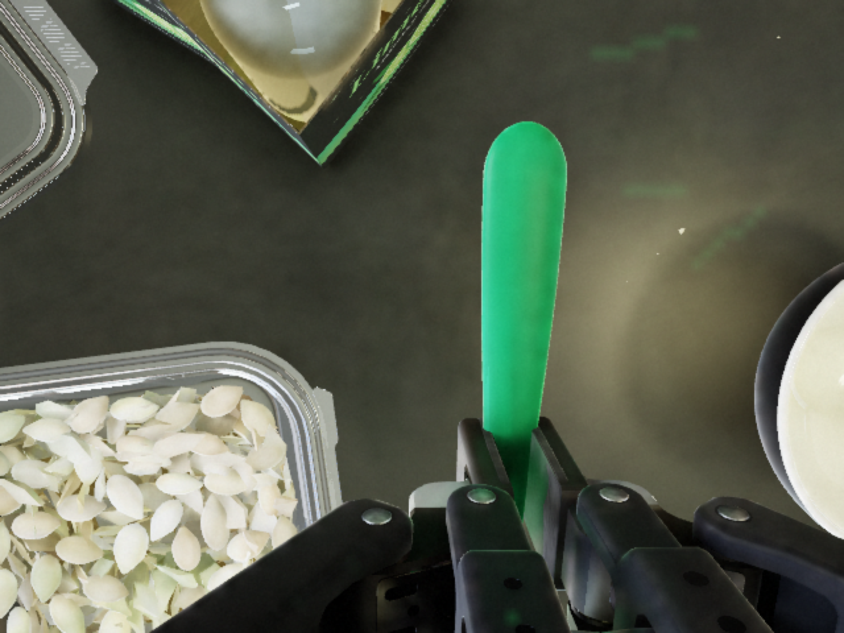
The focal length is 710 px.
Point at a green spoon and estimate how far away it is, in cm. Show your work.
Position in the image: (507, 319)
Edge pixels: (481, 318), (552, 323)
Size in the image = sqrt((552 - 481)^2 + (323 - 318)^2) = 71 px
Actual size ≈ 1.5 cm
Distance from the camera = focal length * actual size / size in the image = 710 * 1.5 / 71 = 15.0 cm
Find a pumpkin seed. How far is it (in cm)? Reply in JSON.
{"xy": [27, 472], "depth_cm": 24.6}
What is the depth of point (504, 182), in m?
0.143
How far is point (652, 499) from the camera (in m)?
0.133
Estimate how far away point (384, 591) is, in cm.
11.0
